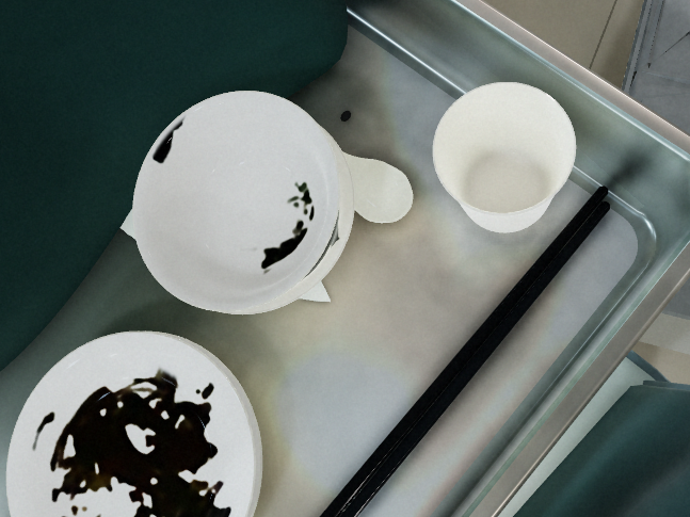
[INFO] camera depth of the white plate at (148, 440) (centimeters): 44
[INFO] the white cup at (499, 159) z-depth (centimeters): 45
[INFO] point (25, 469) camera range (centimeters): 44
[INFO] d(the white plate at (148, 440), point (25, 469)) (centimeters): 7
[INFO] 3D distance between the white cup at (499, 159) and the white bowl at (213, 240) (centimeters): 17
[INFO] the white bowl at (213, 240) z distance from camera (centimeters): 45
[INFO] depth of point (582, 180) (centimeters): 44
